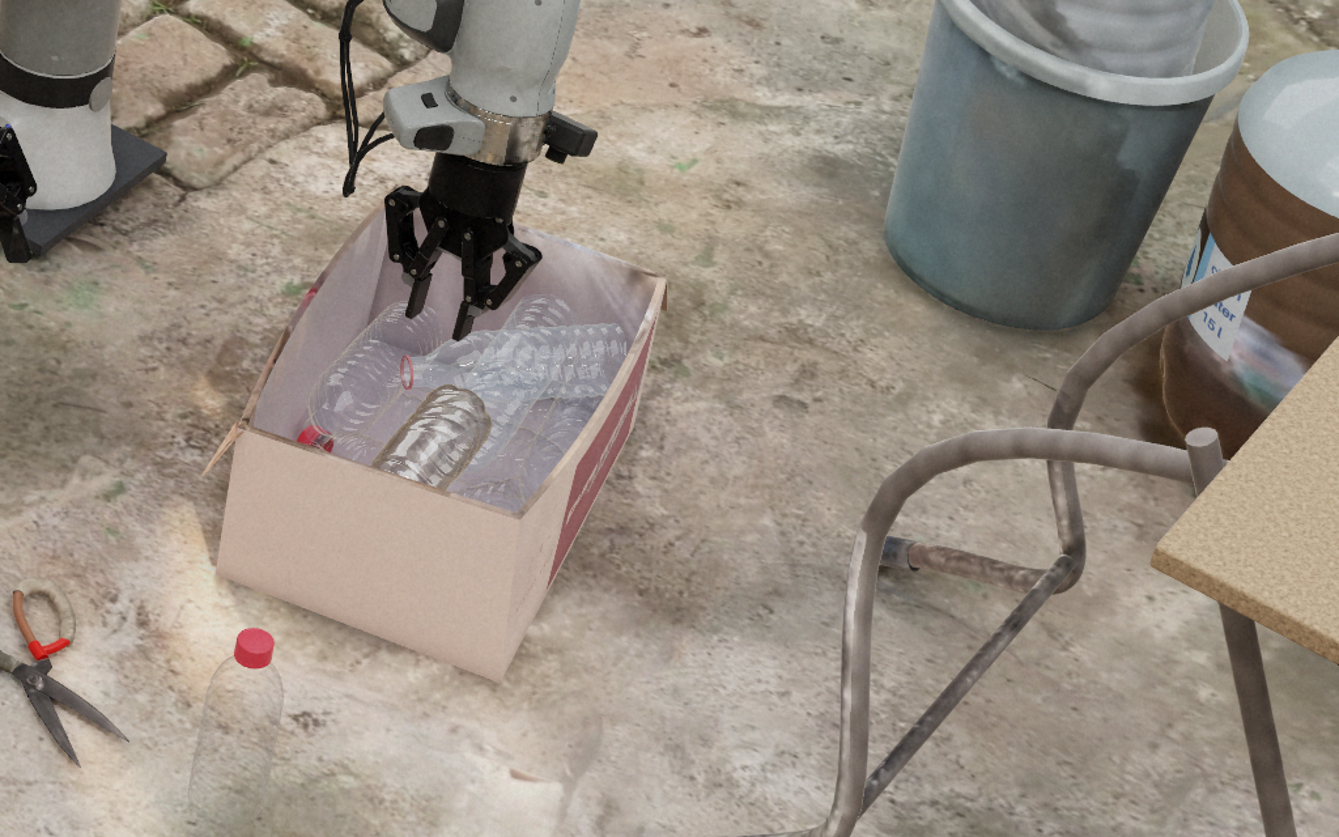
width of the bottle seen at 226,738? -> 6 centimetres
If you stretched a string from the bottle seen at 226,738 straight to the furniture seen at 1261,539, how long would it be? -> 98 centimetres
